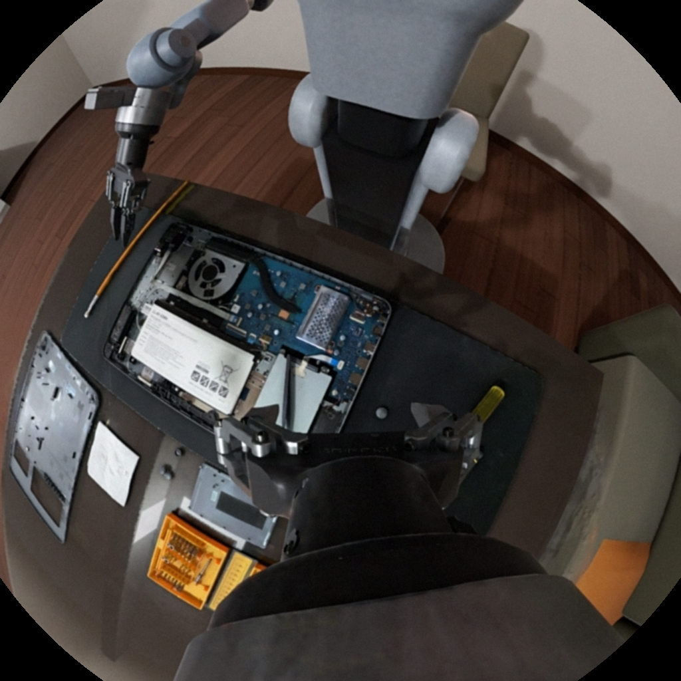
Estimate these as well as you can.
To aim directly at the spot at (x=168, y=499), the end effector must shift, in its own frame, down.
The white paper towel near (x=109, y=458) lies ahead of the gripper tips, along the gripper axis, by 94 millimetres.
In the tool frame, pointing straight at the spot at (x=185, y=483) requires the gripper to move down.
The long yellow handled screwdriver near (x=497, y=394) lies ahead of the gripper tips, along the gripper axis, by 104 millimetres.
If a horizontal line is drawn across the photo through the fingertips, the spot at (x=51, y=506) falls below it.
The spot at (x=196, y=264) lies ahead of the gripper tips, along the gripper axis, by 157 millimetres.
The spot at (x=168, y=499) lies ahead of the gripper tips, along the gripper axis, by 88 millimetres.
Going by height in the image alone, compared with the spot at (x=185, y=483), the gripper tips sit higher.
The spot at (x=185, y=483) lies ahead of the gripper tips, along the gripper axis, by 96 millimetres.
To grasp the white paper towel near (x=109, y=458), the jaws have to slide left.
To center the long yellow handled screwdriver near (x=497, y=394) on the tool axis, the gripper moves 209 millimetres right and 27 millimetres down.
